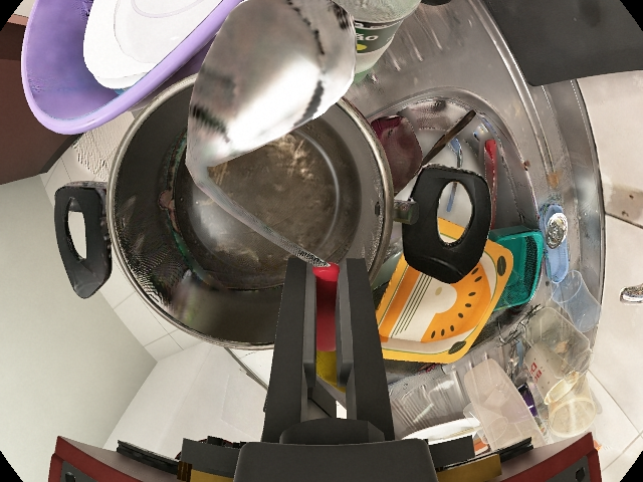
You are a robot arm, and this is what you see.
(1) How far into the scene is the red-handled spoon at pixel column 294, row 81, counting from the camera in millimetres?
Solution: 48
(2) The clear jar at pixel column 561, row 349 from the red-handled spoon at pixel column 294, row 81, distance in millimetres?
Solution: 477
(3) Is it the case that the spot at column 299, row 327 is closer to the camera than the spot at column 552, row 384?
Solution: Yes
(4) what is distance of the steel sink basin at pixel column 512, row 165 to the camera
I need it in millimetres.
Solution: 304
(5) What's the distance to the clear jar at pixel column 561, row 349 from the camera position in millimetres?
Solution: 263
